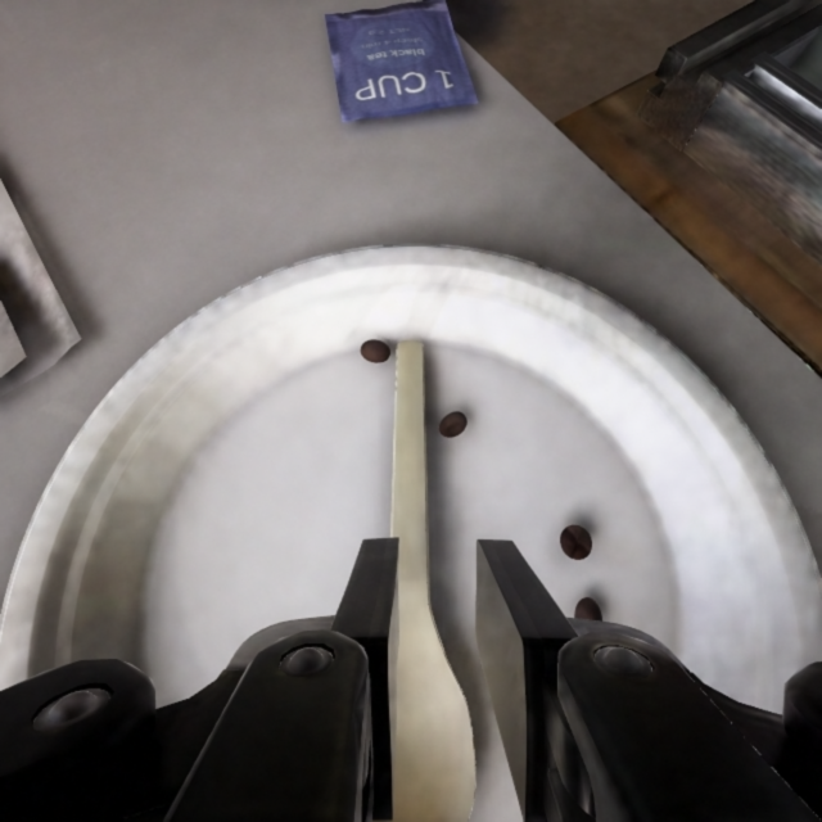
How do I reposition the tool tip sideways and up or down so it's aimed at the blue packet seen at x=374, y=72?
23 mm to the left / 193 mm up
How far apart are the fingertips and the coffee bean seen at x=582, y=547?
65 mm
If I want the jaws centered on pixel x=637, y=403 vertically in the wrist view, how far up or down do I go?
36 mm up
